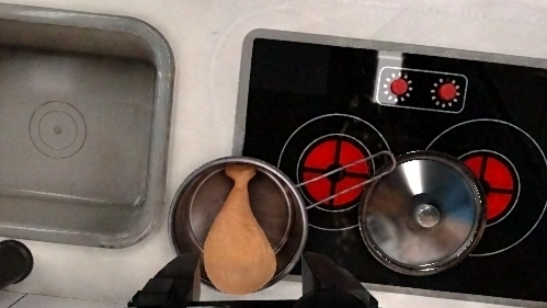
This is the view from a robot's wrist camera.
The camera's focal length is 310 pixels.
how much farther the point at 181,36 is than the toy chicken drumstick @ 247,257	3.9 cm
shallower of the point at 506,35 and the point at 120,78	the point at 506,35
the point at 201,200 depth from viewpoint	24.1 cm
the silver pot lid @ 432,206 depth	24.4 cm
point-to-point distance the point at 160,231–the silver pot lid @ 432,206	21.1 cm
